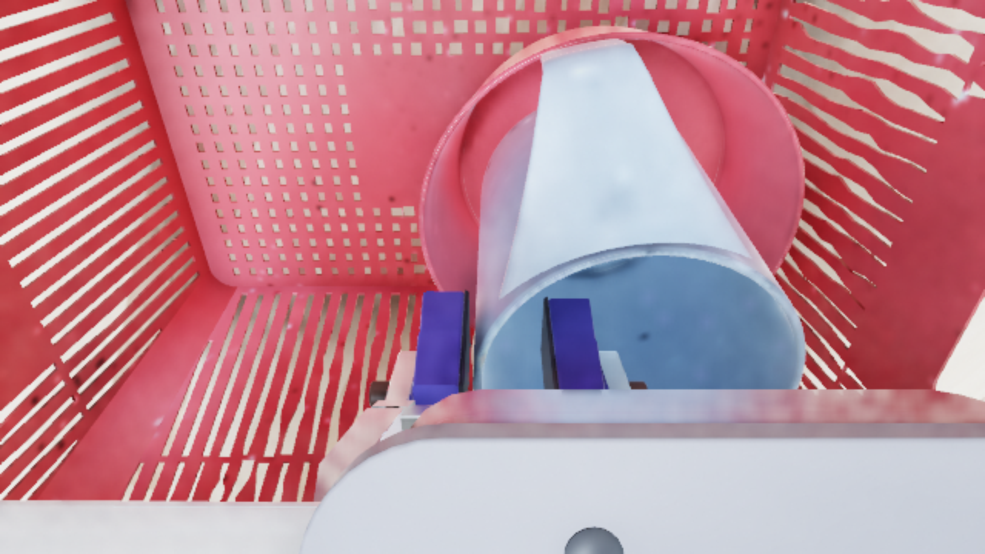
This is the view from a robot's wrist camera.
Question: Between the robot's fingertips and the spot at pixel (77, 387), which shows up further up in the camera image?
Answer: In the camera image, the robot's fingertips appear further up.

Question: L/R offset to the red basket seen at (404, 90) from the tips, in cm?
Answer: I'd say 3.5cm left.

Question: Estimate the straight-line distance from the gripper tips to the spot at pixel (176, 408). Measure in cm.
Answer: Around 13.9cm to the spot at pixel (176, 408).

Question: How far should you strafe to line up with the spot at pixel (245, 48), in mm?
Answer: It comes to 87mm left.

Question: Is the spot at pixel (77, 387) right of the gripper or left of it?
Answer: It's left for the spot at pixel (77, 387).

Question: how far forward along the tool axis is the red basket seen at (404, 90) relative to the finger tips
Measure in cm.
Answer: Something like 9.1cm.

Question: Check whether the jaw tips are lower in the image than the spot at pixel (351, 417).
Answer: No.

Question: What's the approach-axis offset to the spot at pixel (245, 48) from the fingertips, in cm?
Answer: Around 9.1cm forward.

